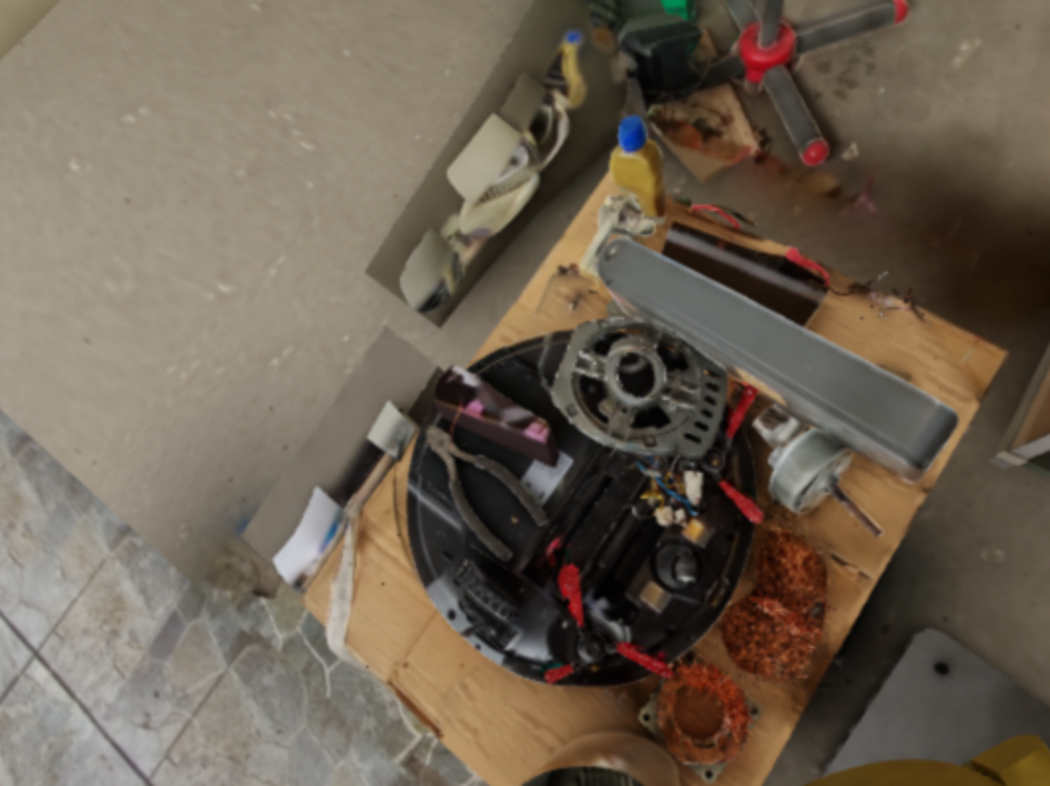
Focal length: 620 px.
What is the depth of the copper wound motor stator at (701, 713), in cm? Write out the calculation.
Real size: about 7.7 cm
Endpoints: (669, 753), (729, 679)
Apparent size = sqrt((729 - 669)^2 + (753 - 679)^2) = 95 px
Distance = focal length * real size / apparent size = 620 * 7.7 / 95 = 50.3 cm
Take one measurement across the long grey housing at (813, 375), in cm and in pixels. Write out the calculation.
Real size: about 33.6 cm
Endpoints: (603, 249), (941, 452)
Apparent size = sqrt((941 - 603)^2 + (452 - 249)^2) = 394 px
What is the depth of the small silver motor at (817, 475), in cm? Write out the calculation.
Real size: about 7.3 cm
Endpoints: (797, 513), (837, 441)
Apparent size = sqrt((837 - 797)^2 + (513 - 441)^2) = 82 px
Distance = focal length * real size / apparent size = 620 * 7.3 / 82 = 55.2 cm
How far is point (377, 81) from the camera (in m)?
1.502
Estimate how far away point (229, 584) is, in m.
1.175
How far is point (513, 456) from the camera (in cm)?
59.0
